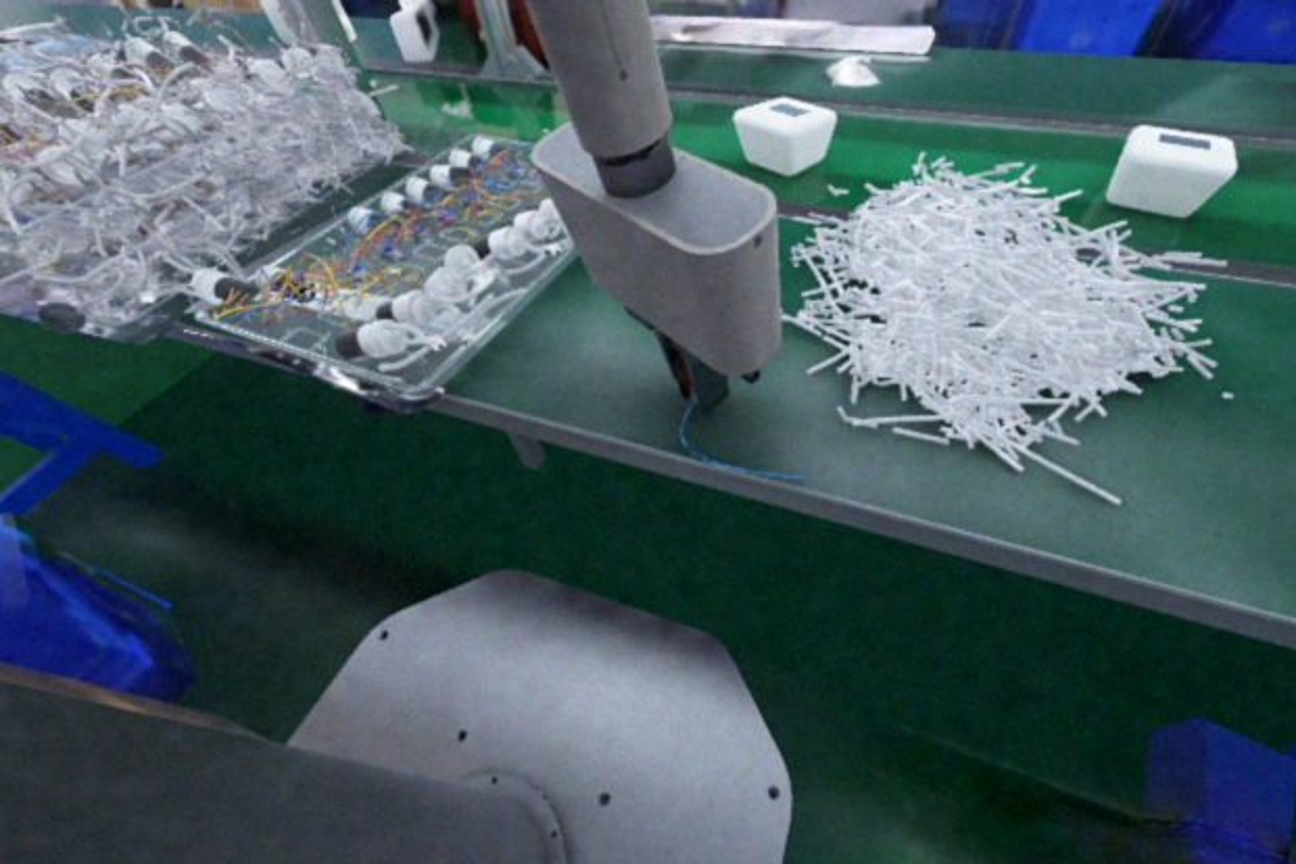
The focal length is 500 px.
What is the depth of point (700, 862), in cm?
51.2
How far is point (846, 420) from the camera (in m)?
0.38
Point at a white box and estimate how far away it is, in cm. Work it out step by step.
Location: (781, 130)
Endpoints: (734, 121), (827, 148)
Apparent size = sqrt((827 - 734)^2 + (148 - 121)^2) = 97 px
Real size ≈ 12.5 cm
Distance from the camera = focal length * real size / apparent size = 500 * 12.5 / 97 = 64.4 cm
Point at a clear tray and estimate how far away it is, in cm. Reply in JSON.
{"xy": [476, 312], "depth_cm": 39.0}
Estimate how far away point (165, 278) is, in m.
0.50
